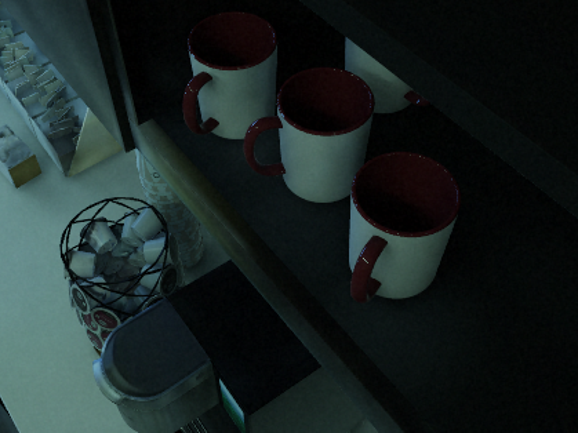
| closer to viewer the mug at pixel [315, 173] vs the coffee pod carousel | the mug |
| the mug at pixel [315, 173] width, estimated | 9.1 centimeters |
